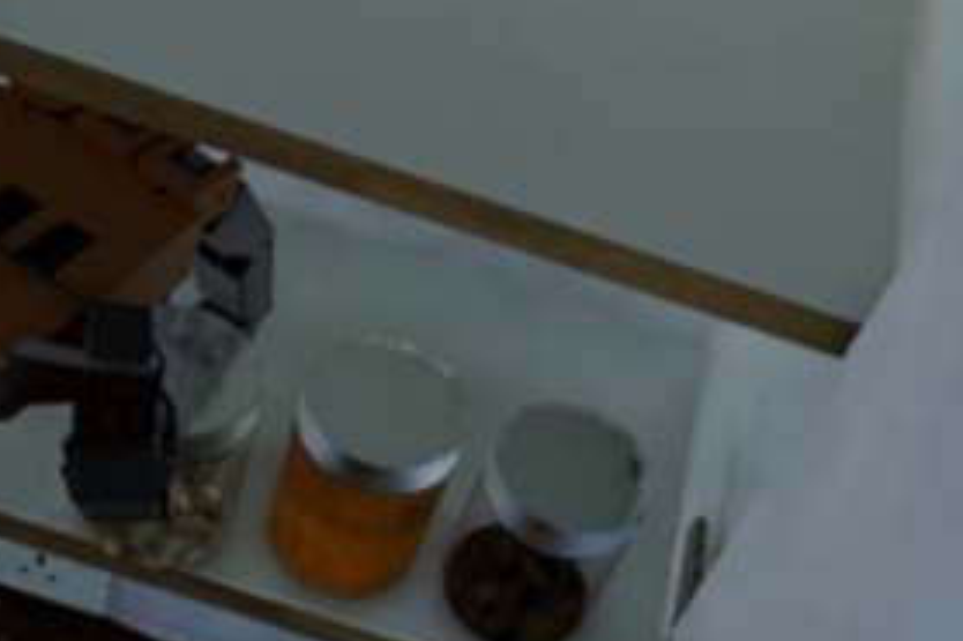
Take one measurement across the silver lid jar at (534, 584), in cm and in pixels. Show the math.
True size ~ 8.0 cm
Edge pixels: (450, 542), (591, 613)
Size in pixels = sqrt((591 - 450)**2 + (613 - 542)**2) = 158 px
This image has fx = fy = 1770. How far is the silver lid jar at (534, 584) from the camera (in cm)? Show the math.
Distance = focal length * true size / size in pixels = 1770 * 8.0 / 158 = 89.6 cm
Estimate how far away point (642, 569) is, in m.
0.977
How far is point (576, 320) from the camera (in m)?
1.090
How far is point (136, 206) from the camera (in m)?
0.741
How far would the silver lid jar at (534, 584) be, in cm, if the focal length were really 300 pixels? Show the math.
Distance = focal length * true size / size in pixels = 300 * 8.0 / 158 = 15.2 cm
